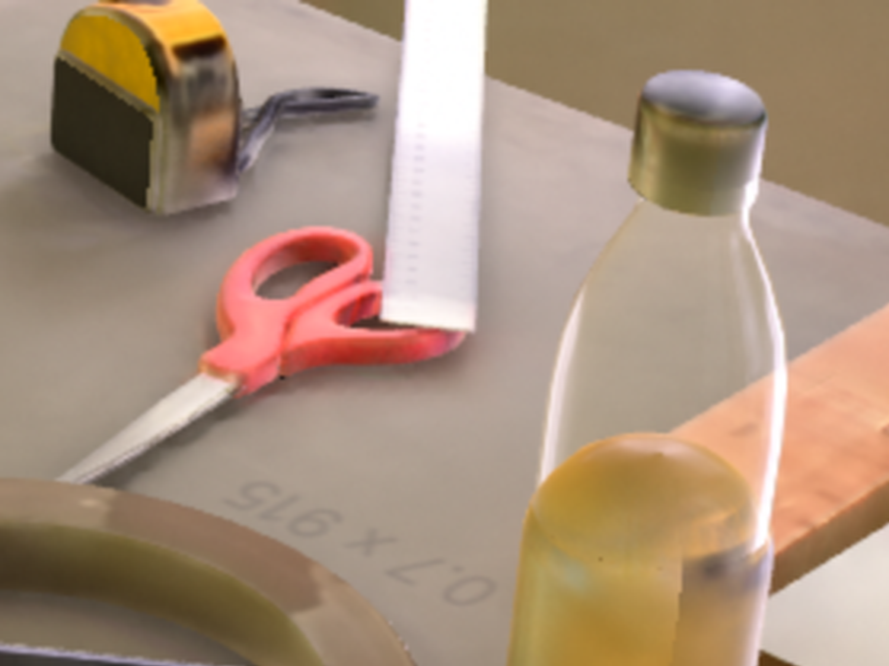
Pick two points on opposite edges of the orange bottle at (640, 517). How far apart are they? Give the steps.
Real size ~ 5.9 cm
Endpoints: (529, 503), (774, 534)
Size in the image = sqrt((774 - 529)**2 + (534 - 503)**2) = 247 px
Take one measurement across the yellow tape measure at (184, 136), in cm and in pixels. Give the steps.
Real size ~ 5.7 cm
Endpoints: (144, 213), (231, 48)
Size in the image = sqrt((231 - 144)**2 + (213 - 48)**2) = 187 px
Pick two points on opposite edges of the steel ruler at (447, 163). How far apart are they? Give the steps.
Real size ~ 2.9 cm
Endpoints: (392, 159), (481, 166)
Size in the image = sqrt((481 - 392)**2 + (166 - 159)**2) = 89 px
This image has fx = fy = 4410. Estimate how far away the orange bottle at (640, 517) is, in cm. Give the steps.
Distance from the camera = focal length * real size / size in the image = 4410 * 5.9 / 247 = 105.3 cm
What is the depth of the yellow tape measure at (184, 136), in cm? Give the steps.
Distance from the camera = focal length * real size / size in the image = 4410 * 5.7 / 187 = 134.4 cm
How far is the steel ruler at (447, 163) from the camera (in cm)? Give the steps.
Distance from the camera = focal length * real size / size in the image = 4410 * 2.9 / 89 = 143.7 cm
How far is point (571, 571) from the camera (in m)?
1.03
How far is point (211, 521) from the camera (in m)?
1.16
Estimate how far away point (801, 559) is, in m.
1.20
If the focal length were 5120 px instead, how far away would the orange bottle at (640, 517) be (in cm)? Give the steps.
Distance from the camera = focal length * real size / size in the image = 5120 * 5.9 / 247 = 122.3 cm
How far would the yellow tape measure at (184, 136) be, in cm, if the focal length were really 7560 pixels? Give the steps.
Distance from the camera = focal length * real size / size in the image = 7560 * 5.7 / 187 = 230.4 cm
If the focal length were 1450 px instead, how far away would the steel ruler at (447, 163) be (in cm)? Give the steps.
Distance from the camera = focal length * real size / size in the image = 1450 * 2.9 / 89 = 47.2 cm
